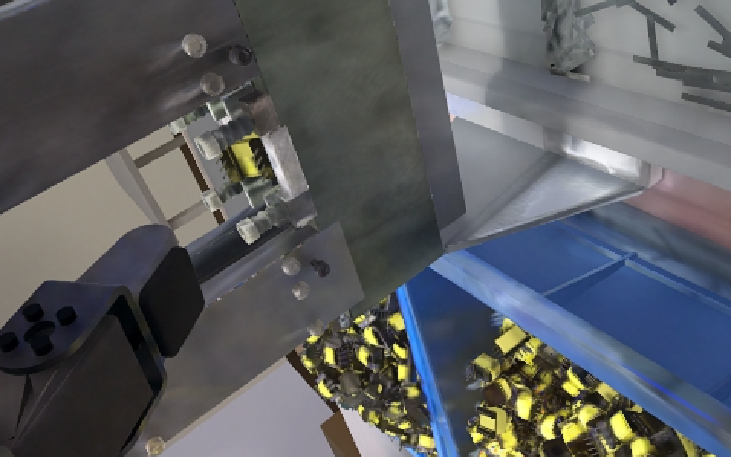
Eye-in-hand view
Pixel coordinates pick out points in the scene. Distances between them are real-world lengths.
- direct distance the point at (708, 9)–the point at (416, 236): 14.6cm
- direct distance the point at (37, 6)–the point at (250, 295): 12.5cm
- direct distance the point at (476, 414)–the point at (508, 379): 6.1cm
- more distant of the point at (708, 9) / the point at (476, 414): the point at (476, 414)
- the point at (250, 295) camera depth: 24.2cm
